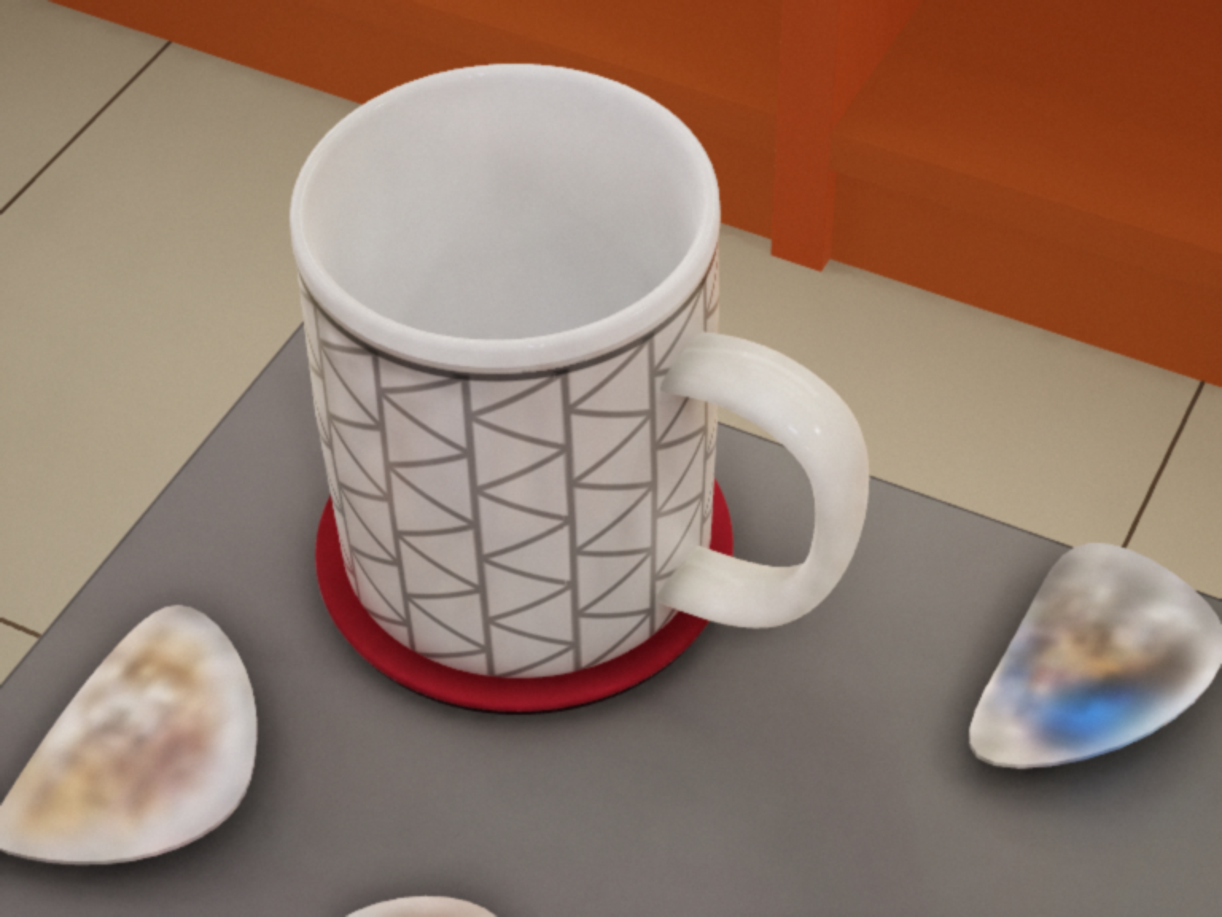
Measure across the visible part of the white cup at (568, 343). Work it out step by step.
Real size ≈ 11.7 cm
Opposite edges: (505, 63), (636, 646)
Size in the image = √((636 − 505)² + (646 − 63)²) = 598 px
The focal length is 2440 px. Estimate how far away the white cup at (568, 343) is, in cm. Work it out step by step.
Distance from the camera = focal length × real size ÷ size in the image = 2440 × 11.7 ÷ 598 = 47.7 cm
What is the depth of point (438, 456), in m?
0.439
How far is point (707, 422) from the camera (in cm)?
46.6
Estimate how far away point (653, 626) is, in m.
0.490
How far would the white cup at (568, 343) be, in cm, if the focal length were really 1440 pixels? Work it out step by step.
Distance from the camera = focal length × real size ÷ size in the image = 1440 × 11.7 ÷ 598 = 28.2 cm
